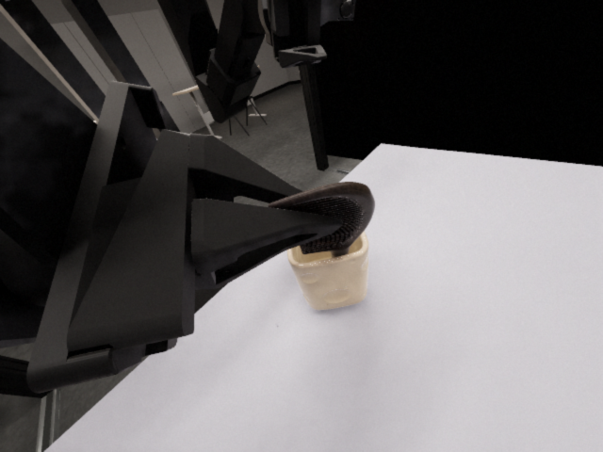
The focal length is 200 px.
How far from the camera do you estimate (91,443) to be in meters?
0.21

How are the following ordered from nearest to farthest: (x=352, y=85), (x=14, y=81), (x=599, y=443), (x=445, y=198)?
(x=14, y=81) → (x=599, y=443) → (x=445, y=198) → (x=352, y=85)

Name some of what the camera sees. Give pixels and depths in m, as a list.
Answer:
- dark brown comb (331, 198): 0.087 m

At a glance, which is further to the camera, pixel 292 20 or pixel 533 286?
pixel 292 20

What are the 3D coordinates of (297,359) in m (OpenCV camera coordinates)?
(-0.005, 0.156, 0.230)

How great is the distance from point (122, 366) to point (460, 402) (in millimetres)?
260

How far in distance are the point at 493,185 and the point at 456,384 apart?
34.4cm

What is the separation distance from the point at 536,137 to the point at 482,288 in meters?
1.12

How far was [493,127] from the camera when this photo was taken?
37.00 inches

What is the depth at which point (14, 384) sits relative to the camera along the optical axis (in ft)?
2.61

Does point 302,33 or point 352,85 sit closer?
point 302,33

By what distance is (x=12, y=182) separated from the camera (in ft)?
0.13

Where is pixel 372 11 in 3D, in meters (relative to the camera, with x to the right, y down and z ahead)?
(0.355, -1.070, 0.980)

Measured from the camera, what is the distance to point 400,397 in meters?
0.19

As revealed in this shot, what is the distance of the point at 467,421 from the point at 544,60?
1242 millimetres

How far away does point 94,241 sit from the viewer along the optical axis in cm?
5.1

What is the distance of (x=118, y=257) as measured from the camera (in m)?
0.05

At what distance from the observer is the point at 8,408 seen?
0.90 meters
